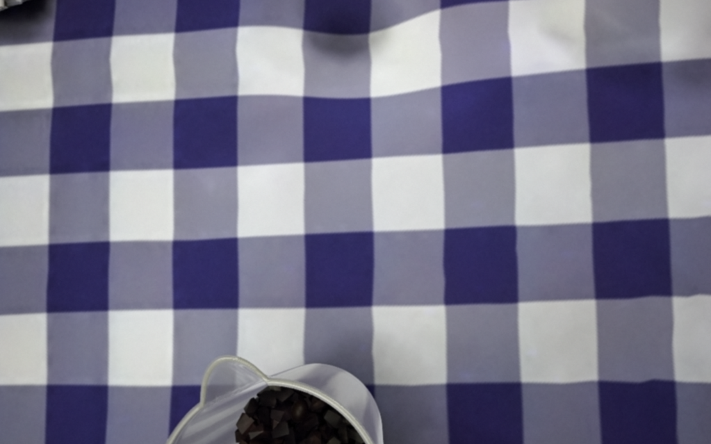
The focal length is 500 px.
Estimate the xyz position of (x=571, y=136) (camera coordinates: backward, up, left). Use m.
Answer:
(-0.281, 0.048, -0.122)

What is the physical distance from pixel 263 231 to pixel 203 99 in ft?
0.297

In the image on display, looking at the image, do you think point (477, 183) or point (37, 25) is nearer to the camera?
point (477, 183)

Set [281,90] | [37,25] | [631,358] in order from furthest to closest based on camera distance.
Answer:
[37,25] → [281,90] → [631,358]

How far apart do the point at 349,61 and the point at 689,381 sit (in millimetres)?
260

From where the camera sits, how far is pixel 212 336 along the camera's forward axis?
0.985 ft

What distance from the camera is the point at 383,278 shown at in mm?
289

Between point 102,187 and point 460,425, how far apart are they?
25.7 centimetres

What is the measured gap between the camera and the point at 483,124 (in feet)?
0.948

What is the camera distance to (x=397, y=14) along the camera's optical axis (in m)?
0.302

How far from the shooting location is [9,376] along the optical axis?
316 millimetres

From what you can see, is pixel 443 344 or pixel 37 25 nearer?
pixel 443 344

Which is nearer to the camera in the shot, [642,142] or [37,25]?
[642,142]

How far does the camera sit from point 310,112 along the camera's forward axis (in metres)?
0.304

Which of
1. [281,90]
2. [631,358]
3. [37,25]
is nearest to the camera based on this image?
[631,358]

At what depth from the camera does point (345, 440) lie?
0.217m

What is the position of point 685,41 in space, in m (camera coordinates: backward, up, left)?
(-0.277, 0.101, -0.184)

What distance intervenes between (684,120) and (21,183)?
1.299 ft

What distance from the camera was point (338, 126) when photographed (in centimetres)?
30.1

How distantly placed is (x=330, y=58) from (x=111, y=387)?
0.237 m

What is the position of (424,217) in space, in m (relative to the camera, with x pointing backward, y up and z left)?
(-0.289, 0.002, -0.040)

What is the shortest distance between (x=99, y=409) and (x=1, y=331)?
8.0cm

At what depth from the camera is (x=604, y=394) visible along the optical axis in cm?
26.6
